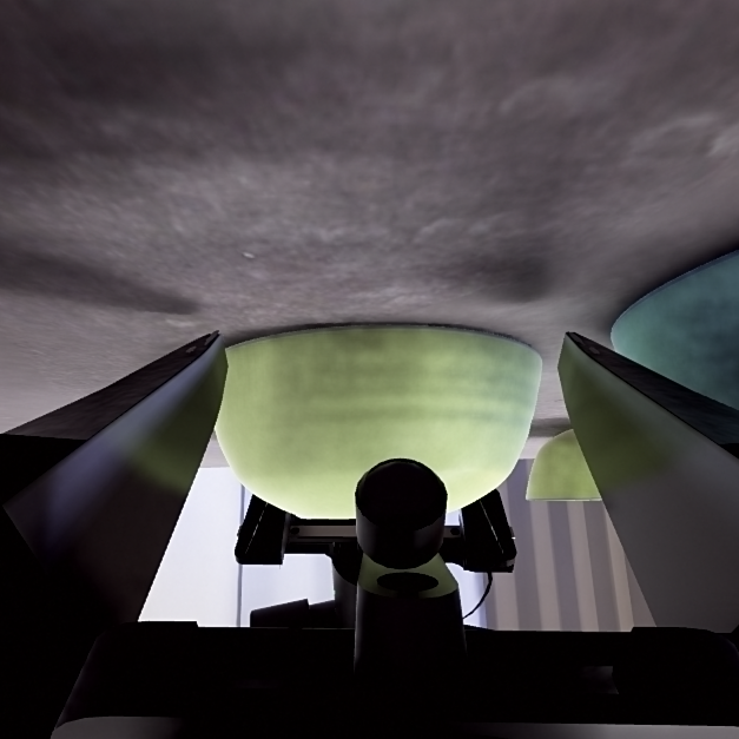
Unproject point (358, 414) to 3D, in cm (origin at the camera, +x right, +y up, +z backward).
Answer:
(-0.3, -1.3, -14.8)

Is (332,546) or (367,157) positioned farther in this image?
(332,546)

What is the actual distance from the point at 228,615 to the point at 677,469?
1499 mm

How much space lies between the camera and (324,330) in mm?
149

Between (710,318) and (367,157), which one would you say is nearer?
(367,157)

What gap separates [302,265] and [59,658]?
79 mm

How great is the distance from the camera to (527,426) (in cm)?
18.2

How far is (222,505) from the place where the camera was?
135.4 cm

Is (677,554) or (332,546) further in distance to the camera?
(332,546)

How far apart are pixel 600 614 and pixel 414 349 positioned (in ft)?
5.034

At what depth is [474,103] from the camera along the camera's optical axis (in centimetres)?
6.6

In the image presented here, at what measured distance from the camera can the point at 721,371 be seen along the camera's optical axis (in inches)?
4.49

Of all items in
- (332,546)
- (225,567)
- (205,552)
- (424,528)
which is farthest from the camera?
(225,567)

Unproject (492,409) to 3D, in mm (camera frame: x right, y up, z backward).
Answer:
(38, -13, -160)

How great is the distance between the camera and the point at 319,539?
12.62 inches

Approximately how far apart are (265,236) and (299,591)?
150.4cm

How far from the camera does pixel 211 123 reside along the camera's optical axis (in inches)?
2.69

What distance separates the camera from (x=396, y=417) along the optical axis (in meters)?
0.149

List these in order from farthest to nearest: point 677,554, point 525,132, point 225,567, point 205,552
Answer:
point 225,567 > point 205,552 > point 677,554 > point 525,132

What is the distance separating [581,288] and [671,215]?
0.035 m

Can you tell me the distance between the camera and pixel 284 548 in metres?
0.302

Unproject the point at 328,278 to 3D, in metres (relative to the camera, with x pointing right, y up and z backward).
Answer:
(-0.010, 0.021, -0.118)

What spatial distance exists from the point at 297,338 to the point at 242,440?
41 mm
